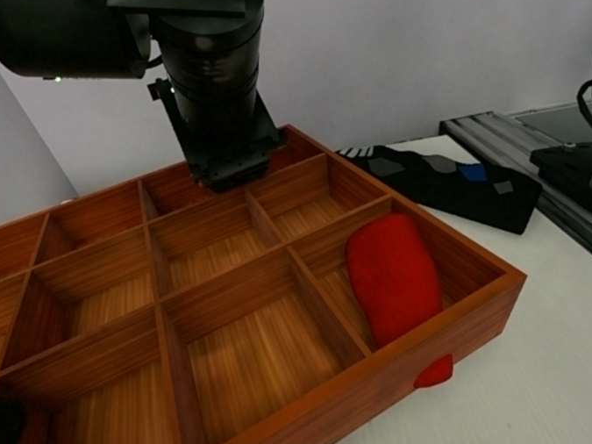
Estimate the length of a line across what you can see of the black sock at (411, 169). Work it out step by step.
Physical size ≈ 25.4 cm
Edge pixels: (344, 149), (534, 207)
Size in the image = √((534 − 344)² + (207 − 149)²) = 199 px
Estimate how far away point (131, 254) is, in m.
0.250
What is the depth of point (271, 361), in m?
0.186
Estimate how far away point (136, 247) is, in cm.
24.8
